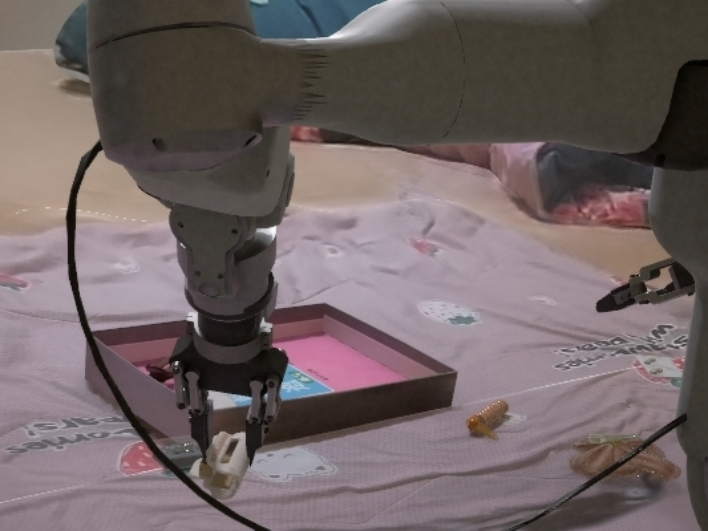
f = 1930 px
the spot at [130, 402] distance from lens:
1.94 m
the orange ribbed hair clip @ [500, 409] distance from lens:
1.98 m
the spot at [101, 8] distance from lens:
1.03 m
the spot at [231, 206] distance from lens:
1.27 m
